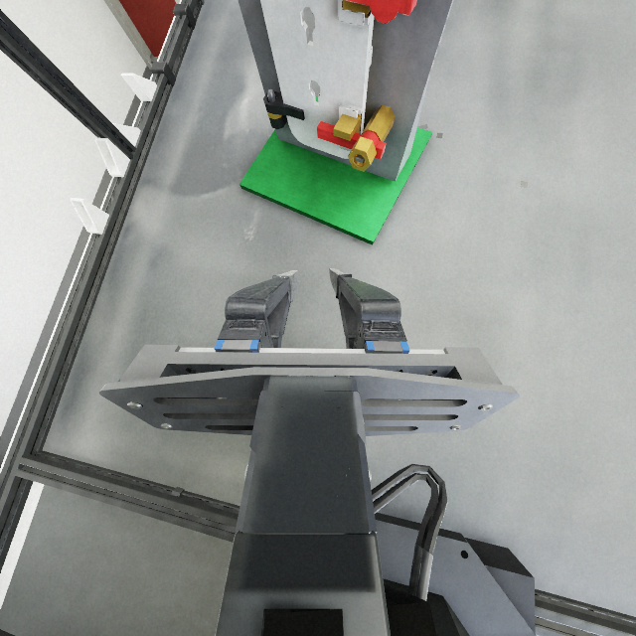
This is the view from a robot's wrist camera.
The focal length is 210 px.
Find the distance between the nut at x=361, y=147 and the camera. Answer in a sentence.
From the viewpoint of this photo, the nut at x=361, y=147 is 18.8 cm away.
What's the camera's distance to the lever at x=325, y=132? Answer in a sentence.
The lever at x=325, y=132 sits 20.3 cm from the camera.
At what distance from the camera does the golden-yellow angled block at x=348, y=122 appear? Answer in a sentence.
The camera depth at the golden-yellow angled block at x=348, y=122 is 19.2 cm.
